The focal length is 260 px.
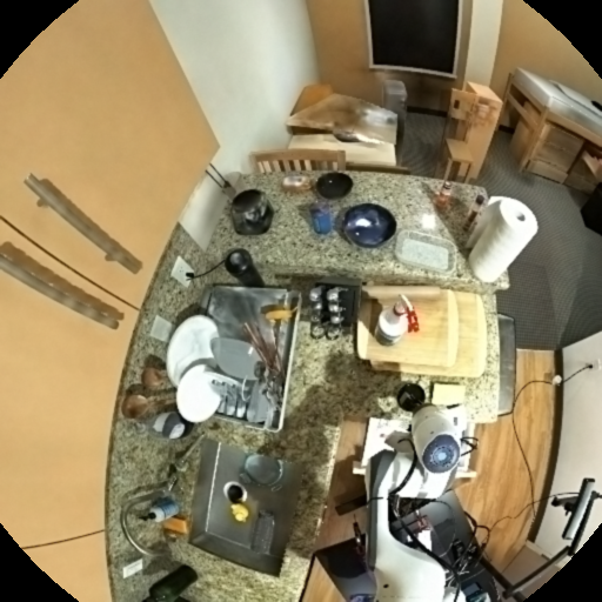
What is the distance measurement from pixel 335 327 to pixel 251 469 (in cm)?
71.1

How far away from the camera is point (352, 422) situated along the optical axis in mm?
1504

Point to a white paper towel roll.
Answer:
(510, 234)

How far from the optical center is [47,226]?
0.178 m

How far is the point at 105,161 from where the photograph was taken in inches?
9.24

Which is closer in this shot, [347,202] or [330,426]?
[330,426]

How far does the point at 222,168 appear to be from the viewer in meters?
1.022

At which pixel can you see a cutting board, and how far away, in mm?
[466, 303], 817 mm

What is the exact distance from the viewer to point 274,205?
102.6 centimetres

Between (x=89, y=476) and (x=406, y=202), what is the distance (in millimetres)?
1196

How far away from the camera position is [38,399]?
0.170m

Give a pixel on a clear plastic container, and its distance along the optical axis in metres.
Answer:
[445,262], 0.791 metres

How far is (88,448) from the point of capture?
0.763 feet

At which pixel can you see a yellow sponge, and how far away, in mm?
(455, 393), 700 mm

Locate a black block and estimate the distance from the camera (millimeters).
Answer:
(349, 303), 722 millimeters

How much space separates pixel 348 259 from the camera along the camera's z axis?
86.2 cm

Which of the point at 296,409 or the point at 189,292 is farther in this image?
the point at 189,292

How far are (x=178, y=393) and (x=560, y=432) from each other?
2.388m

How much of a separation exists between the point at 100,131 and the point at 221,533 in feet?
4.488

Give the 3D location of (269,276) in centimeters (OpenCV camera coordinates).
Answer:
(-12.5, -9.7, 102.6)

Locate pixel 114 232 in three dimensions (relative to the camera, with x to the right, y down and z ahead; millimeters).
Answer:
(-256, -95, 281)
